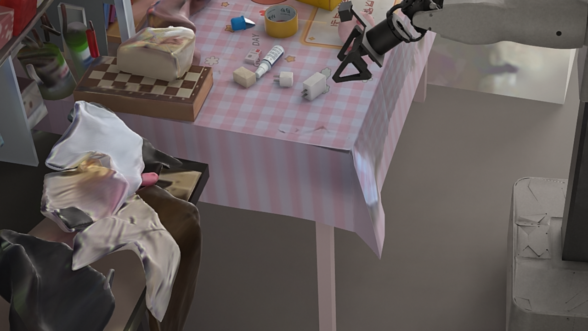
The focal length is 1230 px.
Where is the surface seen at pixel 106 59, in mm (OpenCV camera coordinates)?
(-446, -252, 2915)

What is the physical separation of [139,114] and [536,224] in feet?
3.59

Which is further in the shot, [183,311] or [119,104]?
[119,104]

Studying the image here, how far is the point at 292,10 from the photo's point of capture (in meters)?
3.06

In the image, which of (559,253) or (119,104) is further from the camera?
(559,253)

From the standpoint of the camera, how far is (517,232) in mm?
3187

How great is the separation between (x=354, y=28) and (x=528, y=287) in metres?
0.90

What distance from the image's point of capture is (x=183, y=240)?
2.50 meters

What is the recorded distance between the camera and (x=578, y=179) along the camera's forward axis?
2926 mm

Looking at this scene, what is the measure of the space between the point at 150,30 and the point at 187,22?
15.9 centimetres

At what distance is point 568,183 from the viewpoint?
120.16 inches

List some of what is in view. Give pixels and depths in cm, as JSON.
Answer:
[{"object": "yellow tape roll", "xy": [278, 32], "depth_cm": 302.4}, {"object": "tissue pack", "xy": [172, 48], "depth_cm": 279.4}, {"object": "cream block", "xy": [244, 75], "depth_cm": 288.1}, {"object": "white charger", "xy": [310, 87], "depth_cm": 281.6}]

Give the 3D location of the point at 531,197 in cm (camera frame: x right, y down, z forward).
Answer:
(63.5, 8.7, 328.2)

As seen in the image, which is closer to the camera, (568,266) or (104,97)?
(104,97)

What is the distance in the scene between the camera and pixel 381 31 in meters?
2.44

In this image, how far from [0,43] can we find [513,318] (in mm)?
1405

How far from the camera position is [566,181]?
3326 millimetres

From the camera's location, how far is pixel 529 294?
9.901ft
